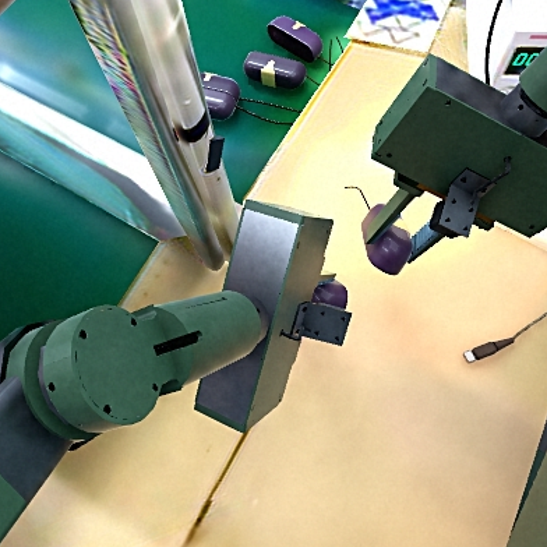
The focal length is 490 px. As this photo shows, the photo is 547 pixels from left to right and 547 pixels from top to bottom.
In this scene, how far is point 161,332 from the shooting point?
23.1cm

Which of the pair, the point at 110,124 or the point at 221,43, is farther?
the point at 221,43

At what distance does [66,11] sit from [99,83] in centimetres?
19.6

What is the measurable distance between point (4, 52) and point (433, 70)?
0.840 m

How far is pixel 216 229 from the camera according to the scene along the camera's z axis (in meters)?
0.544

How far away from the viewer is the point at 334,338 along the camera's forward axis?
1.224ft

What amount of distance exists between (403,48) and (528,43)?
23.3 centimetres

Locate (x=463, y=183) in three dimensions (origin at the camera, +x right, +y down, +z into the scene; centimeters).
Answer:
(14.5, -6.8, 38.2)

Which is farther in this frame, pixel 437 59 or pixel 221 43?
pixel 221 43

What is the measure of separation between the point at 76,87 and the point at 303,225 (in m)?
0.696

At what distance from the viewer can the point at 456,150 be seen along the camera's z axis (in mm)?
363

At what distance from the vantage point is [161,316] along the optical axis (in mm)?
232

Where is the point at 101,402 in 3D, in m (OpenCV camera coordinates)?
(-0.066, 0.050, 0.184)

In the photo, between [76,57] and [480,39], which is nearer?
[480,39]

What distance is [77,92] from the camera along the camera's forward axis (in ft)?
2.720

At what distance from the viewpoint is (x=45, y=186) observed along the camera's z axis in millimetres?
758

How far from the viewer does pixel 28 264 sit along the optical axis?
70.6 cm

